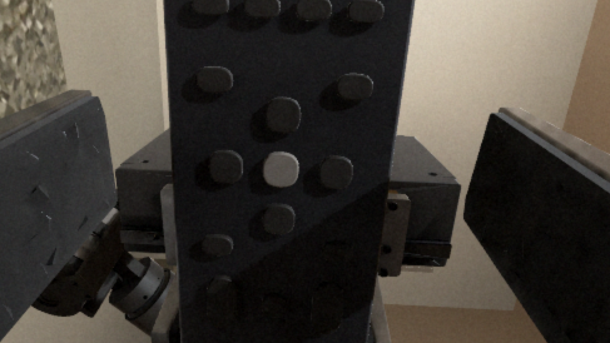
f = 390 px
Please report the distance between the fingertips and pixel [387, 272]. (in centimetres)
11.2
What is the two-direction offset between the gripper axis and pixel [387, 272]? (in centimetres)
4.1 to the right, then 8.2 down
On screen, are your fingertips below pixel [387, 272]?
no
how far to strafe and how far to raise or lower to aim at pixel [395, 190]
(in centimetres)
4.4 to the right, then 5.1 down
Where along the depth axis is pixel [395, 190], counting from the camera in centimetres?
17.6
